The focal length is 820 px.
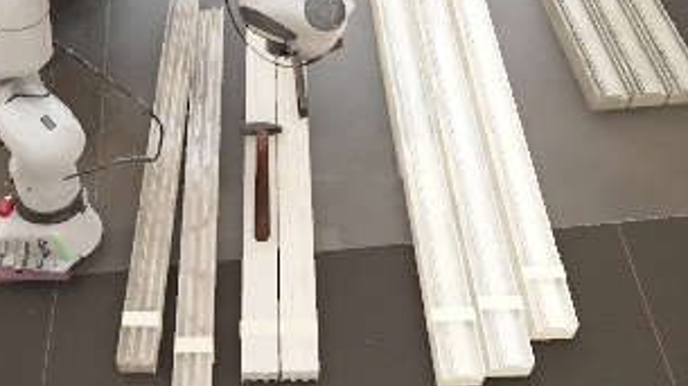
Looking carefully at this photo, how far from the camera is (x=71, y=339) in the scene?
1439mm

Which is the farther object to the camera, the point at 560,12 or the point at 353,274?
the point at 560,12

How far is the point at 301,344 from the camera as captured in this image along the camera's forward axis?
55.97 inches

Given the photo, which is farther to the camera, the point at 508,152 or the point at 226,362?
the point at 508,152

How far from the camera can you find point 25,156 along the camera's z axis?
123.2 centimetres

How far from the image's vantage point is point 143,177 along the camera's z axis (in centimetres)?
168.9

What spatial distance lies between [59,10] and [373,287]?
43.03 inches

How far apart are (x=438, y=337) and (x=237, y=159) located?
1.881ft

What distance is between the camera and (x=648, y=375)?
58.24 inches

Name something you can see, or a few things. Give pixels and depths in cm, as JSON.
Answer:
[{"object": "hammer", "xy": [260, 206], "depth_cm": 157.8}]

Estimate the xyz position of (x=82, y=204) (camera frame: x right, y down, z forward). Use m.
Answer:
(-0.479, 0.020, 1.461)

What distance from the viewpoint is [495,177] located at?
1695 mm

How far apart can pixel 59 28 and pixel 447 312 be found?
1.178 m

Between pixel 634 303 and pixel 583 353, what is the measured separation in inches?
5.93

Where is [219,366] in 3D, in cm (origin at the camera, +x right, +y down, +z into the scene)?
(-21.9, 30.7, 142.8)

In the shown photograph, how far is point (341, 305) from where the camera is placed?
152.4 cm

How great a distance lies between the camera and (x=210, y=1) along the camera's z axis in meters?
2.052
